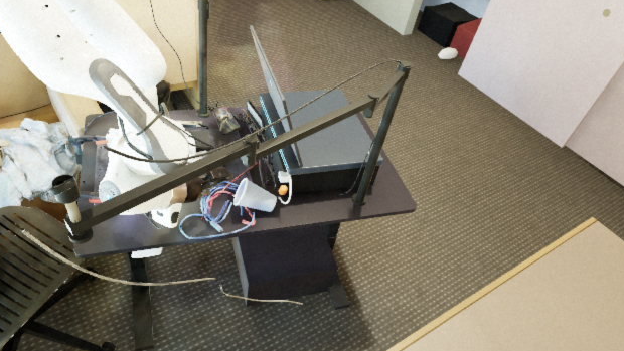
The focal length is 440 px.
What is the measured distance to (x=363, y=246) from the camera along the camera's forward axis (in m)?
2.16

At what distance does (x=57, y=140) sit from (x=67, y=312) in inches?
26.39

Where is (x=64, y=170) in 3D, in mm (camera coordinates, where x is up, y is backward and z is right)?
(19, -1635, -921)

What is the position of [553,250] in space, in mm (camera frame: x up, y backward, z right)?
(-220, -1274, 704)

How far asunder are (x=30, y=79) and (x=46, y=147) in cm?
39.3

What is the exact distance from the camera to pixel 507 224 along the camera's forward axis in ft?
8.07

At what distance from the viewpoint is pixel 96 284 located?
5.899 ft

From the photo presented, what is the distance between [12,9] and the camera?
71.2 cm

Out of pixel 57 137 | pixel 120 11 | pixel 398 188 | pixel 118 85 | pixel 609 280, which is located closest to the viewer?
pixel 118 85

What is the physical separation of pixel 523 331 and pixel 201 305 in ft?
4.04

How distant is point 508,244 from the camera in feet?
7.71

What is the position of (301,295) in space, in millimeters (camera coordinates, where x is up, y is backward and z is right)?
(-519, -1894, -46)

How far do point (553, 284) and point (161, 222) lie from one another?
1.04 meters

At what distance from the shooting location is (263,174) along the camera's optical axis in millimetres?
1436

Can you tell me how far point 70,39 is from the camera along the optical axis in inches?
30.39

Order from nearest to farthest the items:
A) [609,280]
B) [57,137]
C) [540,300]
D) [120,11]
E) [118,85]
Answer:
[118,85], [120,11], [540,300], [609,280], [57,137]

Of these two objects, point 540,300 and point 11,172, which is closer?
point 540,300

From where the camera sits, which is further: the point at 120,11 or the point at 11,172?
the point at 11,172

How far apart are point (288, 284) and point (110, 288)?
0.73 metres

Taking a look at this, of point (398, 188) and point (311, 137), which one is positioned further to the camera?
point (398, 188)

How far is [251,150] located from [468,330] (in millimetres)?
705

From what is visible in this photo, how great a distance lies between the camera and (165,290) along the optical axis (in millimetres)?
1827

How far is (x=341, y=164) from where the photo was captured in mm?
1328
